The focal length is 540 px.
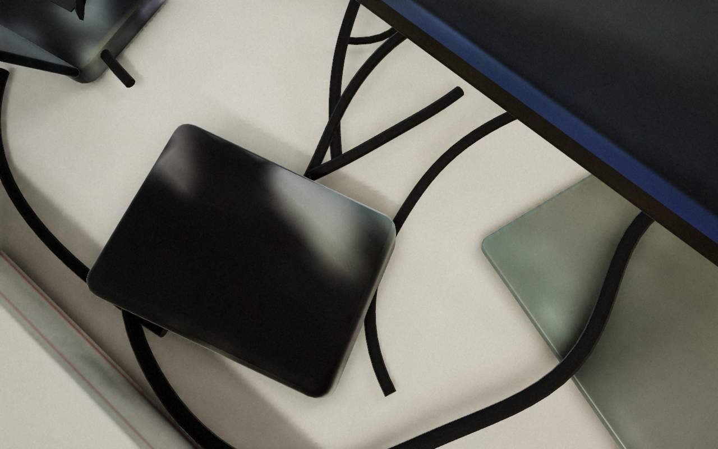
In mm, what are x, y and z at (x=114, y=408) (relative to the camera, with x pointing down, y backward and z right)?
(68, -198, -90)

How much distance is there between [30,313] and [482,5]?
0.678ft

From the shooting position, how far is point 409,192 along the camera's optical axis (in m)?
0.269

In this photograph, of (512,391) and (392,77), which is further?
(392,77)

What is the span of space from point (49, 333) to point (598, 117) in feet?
0.701

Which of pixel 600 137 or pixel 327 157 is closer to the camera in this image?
pixel 600 137

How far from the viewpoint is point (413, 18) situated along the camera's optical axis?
160mm

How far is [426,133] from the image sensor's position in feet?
0.916

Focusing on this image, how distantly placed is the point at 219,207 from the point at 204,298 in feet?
0.130

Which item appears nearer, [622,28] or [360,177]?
[622,28]

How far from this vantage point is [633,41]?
4.39 inches

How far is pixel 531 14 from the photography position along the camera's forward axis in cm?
12.6

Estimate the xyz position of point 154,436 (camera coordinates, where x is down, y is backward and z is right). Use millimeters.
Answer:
(80, -203, -78)

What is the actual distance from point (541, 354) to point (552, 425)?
0.030 m

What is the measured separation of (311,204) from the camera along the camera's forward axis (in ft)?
0.775

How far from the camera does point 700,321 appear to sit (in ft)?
0.776

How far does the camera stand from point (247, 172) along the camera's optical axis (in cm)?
23.8
